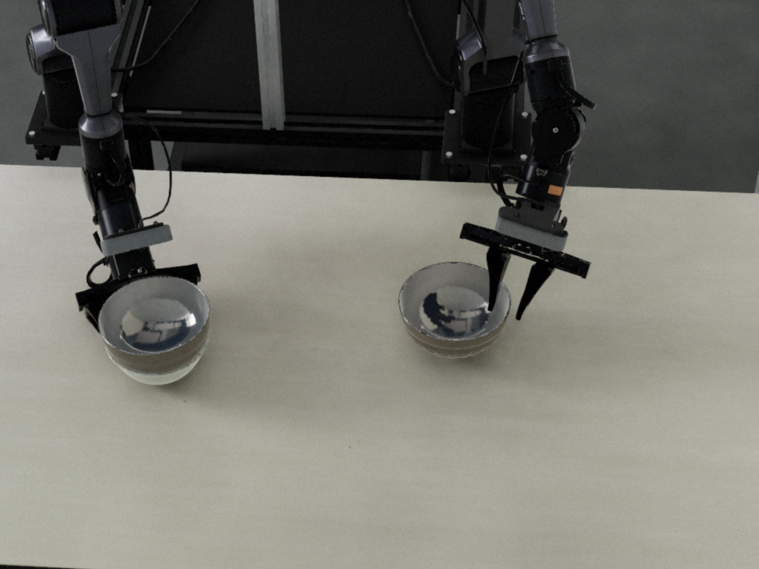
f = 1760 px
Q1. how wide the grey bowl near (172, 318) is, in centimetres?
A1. 14

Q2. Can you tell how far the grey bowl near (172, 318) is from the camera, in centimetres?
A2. 226

